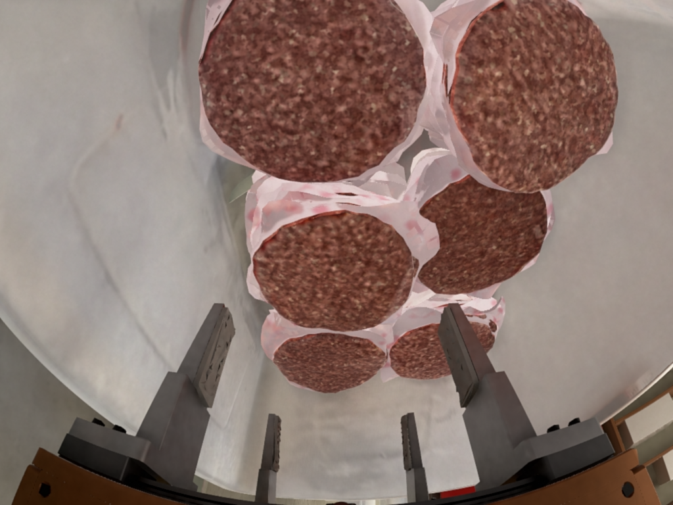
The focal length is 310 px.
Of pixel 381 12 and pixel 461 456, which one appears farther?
pixel 461 456

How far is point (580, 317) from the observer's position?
7.39 inches

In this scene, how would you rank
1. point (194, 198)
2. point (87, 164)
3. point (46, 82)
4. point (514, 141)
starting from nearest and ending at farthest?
point (46, 82)
point (87, 164)
point (514, 141)
point (194, 198)

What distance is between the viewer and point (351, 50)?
0.451ft

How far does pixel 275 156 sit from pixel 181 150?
2.32 inches

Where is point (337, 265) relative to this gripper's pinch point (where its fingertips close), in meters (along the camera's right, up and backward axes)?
(0.001, 0.019, -0.093)

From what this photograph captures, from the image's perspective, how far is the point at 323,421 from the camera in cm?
33.0

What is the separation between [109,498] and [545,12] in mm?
233

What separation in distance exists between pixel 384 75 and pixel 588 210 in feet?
0.572

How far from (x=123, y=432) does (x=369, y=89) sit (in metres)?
0.177

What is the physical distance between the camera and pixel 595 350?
168 millimetres

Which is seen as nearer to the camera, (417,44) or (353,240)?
(417,44)

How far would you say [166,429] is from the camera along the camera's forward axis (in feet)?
0.215

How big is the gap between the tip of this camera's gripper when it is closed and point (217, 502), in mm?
81

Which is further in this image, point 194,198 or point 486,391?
point 194,198

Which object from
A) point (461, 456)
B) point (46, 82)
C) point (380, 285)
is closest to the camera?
point (46, 82)

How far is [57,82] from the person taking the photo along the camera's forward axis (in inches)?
2.70

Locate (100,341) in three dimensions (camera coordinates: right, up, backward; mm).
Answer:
(-104, -39, -107)

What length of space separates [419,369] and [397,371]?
0.026 meters

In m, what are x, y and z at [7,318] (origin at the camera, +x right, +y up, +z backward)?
(-0.111, -0.022, -0.062)

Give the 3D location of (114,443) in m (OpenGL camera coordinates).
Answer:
(-0.055, -0.047, -0.053)

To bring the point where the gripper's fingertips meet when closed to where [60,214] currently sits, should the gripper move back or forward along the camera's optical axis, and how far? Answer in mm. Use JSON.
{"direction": "back", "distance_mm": 39}

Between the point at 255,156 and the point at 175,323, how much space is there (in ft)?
0.373

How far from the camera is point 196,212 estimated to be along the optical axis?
195 mm

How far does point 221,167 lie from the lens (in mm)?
227

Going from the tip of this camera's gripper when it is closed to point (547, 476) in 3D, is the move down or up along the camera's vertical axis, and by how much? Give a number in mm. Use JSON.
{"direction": "down", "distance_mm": 24}

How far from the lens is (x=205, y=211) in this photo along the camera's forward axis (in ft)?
0.685
